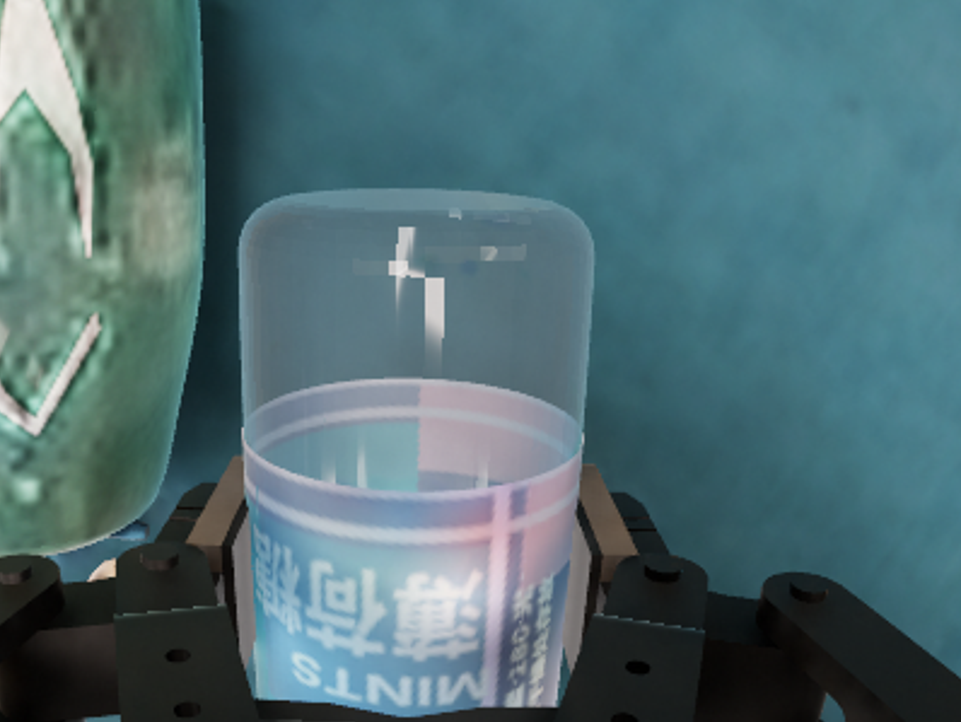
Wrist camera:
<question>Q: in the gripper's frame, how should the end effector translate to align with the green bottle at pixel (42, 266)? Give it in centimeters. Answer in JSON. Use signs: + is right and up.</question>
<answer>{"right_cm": -6.5, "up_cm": 4.2}</answer>
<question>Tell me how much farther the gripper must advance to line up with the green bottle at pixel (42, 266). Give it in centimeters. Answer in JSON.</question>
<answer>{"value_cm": 1.0}</answer>
